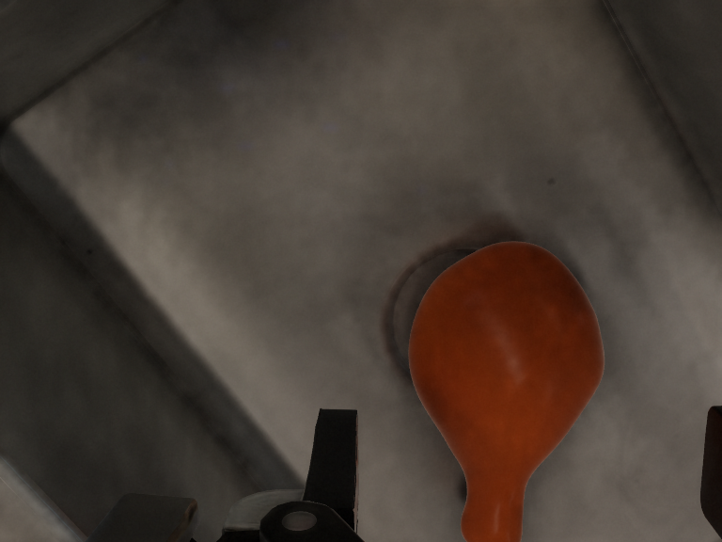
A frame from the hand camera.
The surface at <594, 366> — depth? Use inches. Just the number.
8
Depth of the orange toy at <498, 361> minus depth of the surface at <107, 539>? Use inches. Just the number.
4
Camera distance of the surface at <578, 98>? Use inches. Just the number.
8
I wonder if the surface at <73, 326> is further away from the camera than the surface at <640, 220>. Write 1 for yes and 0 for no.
0
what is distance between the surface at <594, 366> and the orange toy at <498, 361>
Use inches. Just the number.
1
